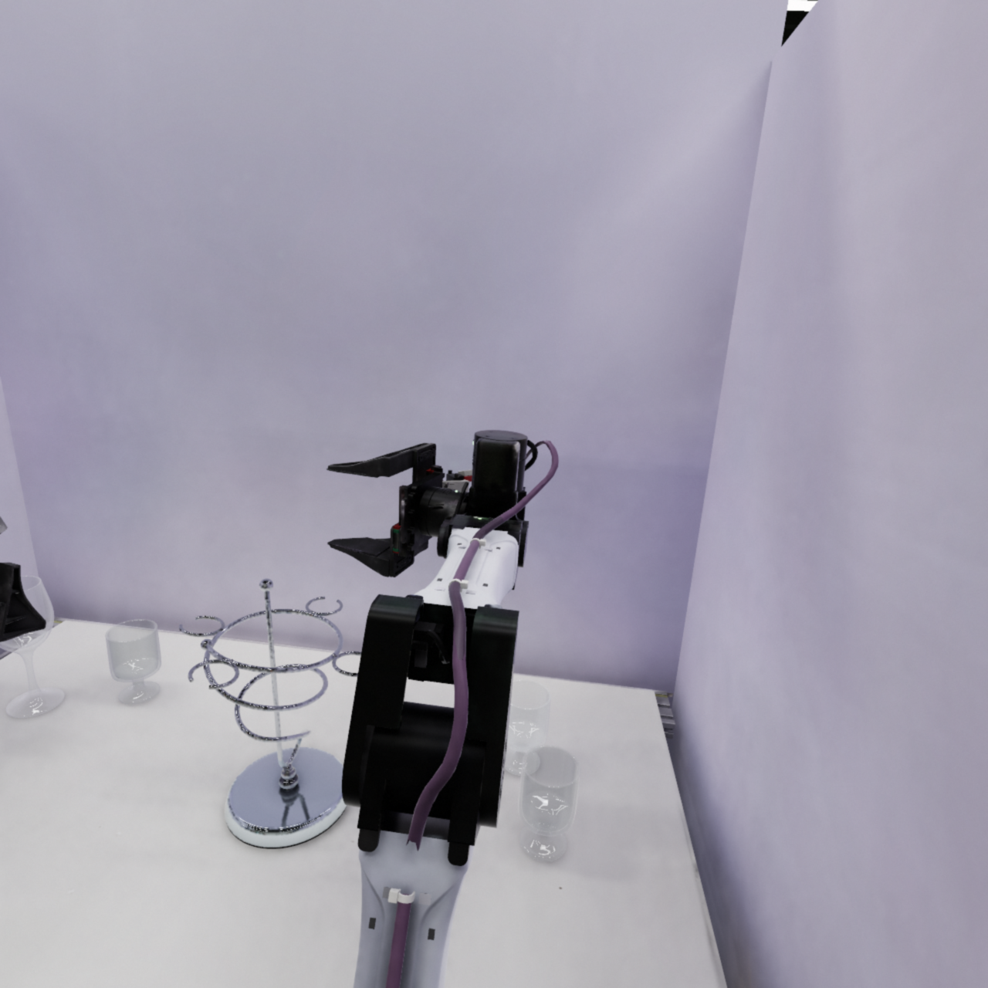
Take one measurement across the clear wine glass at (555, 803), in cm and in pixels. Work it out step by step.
Actual size ≈ 6.8 cm
Edges: (518, 800), (576, 806)
Size in pixels = √((576 − 518)² + (806 − 800)²) = 58 px
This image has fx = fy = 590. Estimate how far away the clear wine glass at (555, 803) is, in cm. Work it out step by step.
Depth = focal length × actual size / size in pixels = 590 × 6.8 / 58 = 69.2 cm
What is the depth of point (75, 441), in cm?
103.9
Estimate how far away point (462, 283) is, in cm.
88.7
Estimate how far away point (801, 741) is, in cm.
53.5
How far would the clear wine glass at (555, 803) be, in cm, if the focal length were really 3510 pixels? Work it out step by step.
Depth = focal length × actual size / size in pixels = 3510 × 6.8 / 58 = 411.5 cm
